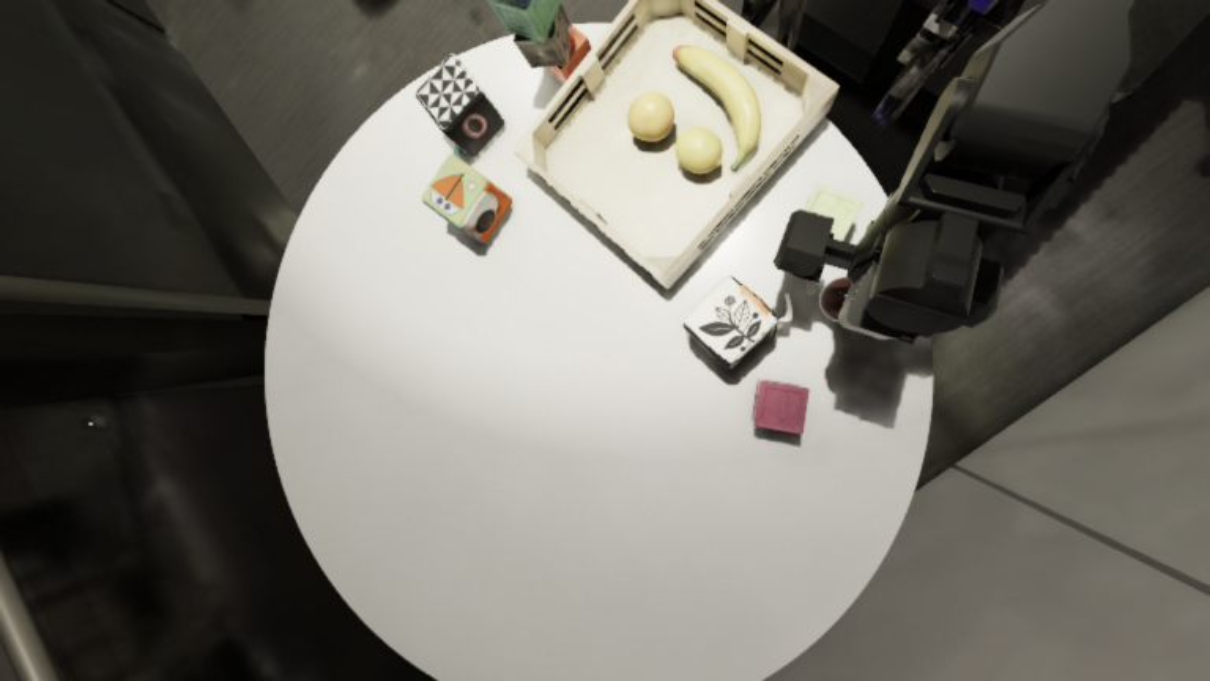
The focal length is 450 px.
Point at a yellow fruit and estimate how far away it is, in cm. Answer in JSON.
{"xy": [695, 155], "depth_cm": 55.0}
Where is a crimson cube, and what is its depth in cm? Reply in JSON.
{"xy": [791, 399], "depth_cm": 51.3}
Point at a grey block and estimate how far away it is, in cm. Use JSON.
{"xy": [549, 54], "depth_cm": 57.3}
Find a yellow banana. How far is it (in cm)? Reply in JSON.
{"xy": [733, 89], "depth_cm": 55.2}
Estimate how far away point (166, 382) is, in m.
1.287
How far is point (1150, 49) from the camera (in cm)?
46.5
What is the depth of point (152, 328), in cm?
120.8
